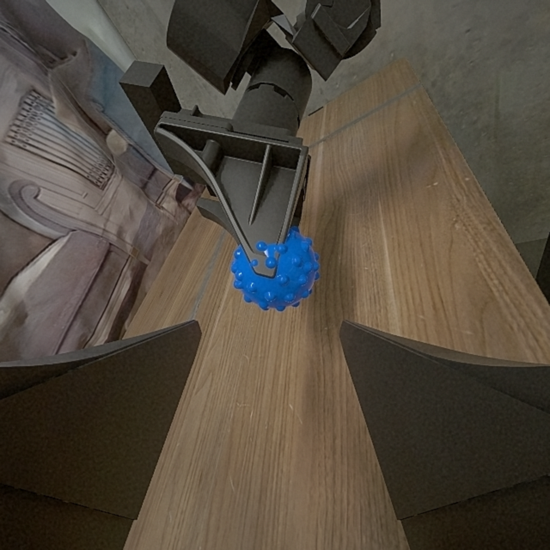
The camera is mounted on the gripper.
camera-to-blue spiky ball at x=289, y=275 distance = 0.138 m.
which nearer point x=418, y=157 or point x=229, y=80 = Point x=229, y=80.
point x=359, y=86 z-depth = 0.645 m.
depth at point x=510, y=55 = 0.566 m.
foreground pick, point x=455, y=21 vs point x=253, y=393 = Point x=253, y=393.
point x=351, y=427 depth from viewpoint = 0.210 m.
